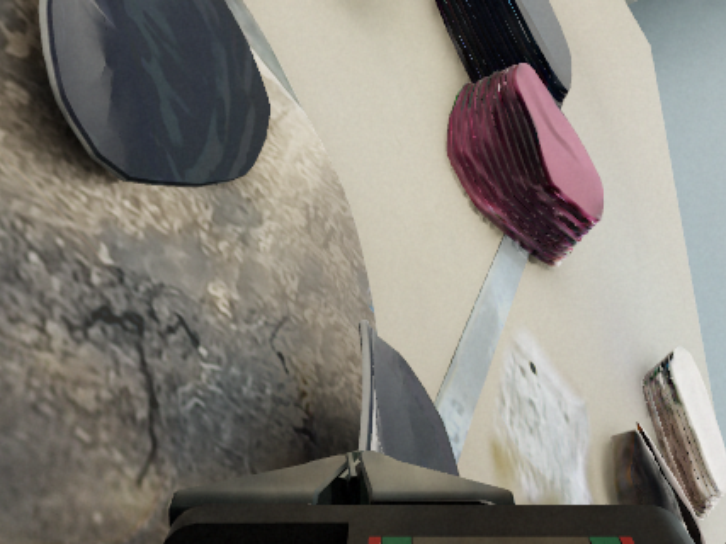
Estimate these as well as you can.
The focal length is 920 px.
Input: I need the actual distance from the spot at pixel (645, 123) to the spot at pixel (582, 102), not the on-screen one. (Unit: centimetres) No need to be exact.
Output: 24 centimetres
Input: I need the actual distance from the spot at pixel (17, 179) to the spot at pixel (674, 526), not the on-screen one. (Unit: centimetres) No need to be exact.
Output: 18 centimetres
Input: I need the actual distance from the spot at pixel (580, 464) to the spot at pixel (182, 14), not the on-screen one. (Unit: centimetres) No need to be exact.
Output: 33 centimetres
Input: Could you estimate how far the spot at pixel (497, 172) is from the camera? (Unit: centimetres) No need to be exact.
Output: 51 centimetres
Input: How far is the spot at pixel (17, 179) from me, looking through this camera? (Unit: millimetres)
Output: 233 millimetres
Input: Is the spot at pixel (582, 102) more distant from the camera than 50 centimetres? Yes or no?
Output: yes
